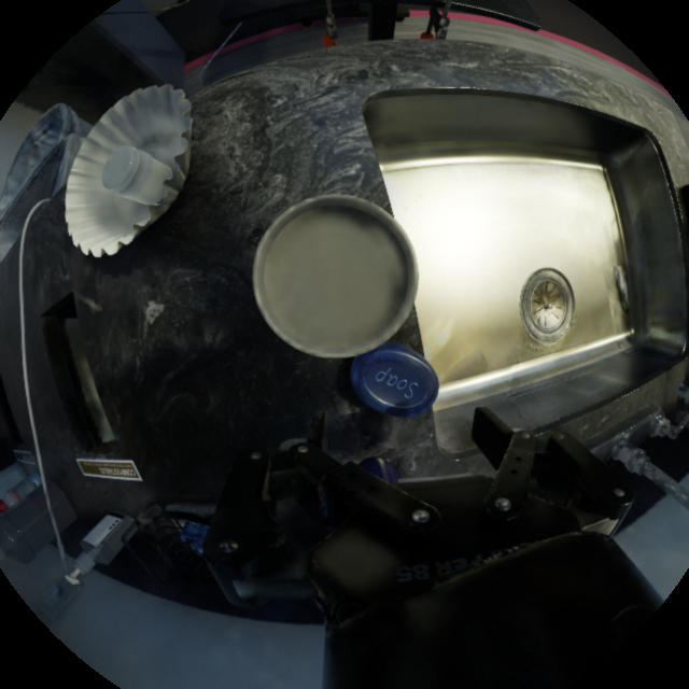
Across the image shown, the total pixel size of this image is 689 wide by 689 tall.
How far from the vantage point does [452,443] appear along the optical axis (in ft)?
0.978

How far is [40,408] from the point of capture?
29.6 centimetres

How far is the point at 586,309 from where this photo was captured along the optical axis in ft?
1.201

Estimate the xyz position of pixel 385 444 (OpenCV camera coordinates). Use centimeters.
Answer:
(4.0, 9.7, 26.2)

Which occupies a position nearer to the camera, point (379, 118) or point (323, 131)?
point (323, 131)

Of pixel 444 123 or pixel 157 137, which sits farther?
pixel 444 123

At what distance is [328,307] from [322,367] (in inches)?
6.00

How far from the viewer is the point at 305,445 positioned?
10.9 cm

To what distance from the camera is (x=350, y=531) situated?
6.7cm

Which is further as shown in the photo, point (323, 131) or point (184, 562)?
point (184, 562)

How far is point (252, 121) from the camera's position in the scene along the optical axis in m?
0.209

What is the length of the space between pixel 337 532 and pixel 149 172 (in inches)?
11.70

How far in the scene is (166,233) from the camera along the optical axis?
234 mm

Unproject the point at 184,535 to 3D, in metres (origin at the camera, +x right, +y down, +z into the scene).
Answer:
(-0.166, 0.198, 0.213)

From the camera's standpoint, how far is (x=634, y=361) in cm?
30.3

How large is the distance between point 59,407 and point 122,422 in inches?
7.09

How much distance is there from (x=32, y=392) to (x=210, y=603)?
1.589 feet
